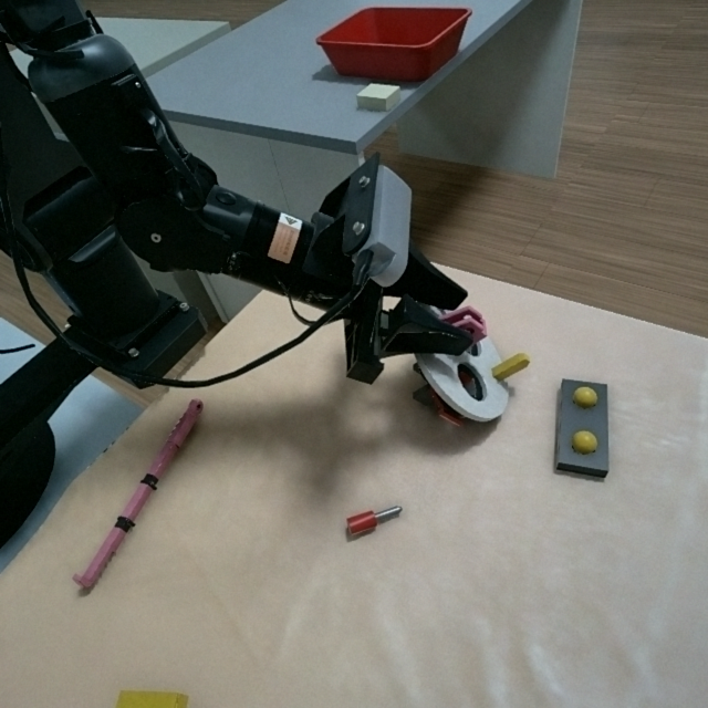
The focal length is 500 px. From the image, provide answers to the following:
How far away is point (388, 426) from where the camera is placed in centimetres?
44.7

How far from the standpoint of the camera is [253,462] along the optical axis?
1.463ft

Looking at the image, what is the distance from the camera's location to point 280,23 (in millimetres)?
1339

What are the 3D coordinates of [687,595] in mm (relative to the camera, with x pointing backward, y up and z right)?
(-325, -159, 219)

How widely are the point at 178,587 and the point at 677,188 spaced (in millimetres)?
2056

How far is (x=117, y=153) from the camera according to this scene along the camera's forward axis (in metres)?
0.284

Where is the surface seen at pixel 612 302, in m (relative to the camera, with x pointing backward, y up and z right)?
(-1.479, 0.154, 0.772)

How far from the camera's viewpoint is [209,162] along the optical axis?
1113mm

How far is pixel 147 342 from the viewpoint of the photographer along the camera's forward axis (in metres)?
0.504

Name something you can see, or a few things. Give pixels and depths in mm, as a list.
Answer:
- pin (371,519): 381 mm
- red container (391,50): 905 mm
- small cream block (386,100): 865 mm
- pink rod (181,431): 467 mm
- black rectangular block (596,466): 380 mm

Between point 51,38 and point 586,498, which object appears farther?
point 586,498

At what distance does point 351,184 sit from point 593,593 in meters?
0.318

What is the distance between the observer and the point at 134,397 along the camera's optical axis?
5.061 ft

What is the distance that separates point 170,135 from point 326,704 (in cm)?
37.2

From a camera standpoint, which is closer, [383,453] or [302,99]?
[383,453]

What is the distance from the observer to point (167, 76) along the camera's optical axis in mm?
1203

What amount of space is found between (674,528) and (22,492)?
0.673m

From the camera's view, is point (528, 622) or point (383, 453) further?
point (383, 453)
